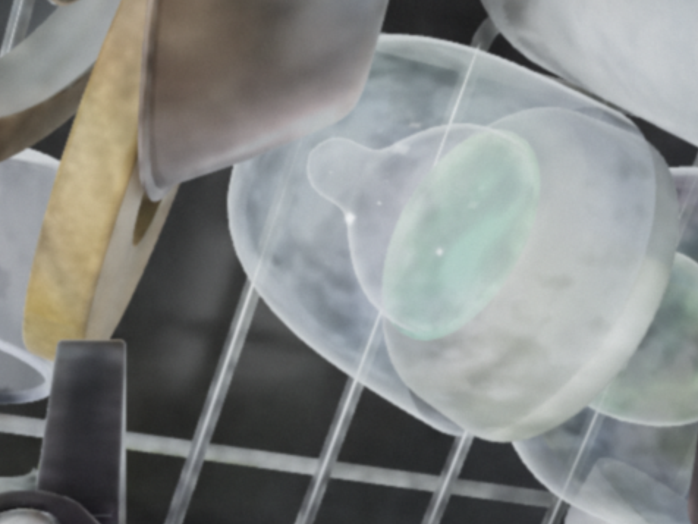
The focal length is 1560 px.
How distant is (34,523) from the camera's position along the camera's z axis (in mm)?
116

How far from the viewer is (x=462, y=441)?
35.0 cm

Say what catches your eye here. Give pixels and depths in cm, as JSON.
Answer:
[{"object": "metal kitchen utensil", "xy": [295, 27], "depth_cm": 19.7}]

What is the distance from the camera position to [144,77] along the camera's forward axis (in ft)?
0.627

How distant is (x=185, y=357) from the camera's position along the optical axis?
37.9 cm

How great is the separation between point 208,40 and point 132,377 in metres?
0.195

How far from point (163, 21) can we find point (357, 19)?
27 millimetres

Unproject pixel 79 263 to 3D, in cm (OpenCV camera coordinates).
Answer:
(-3.8, 0.0, 22.0)

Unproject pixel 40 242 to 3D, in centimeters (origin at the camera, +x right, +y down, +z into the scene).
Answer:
(-4.4, -0.3, 21.9)

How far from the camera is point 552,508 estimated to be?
36.8 centimetres

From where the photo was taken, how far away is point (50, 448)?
13.5 cm

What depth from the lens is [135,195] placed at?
9.00 inches

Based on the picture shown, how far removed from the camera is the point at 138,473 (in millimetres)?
387
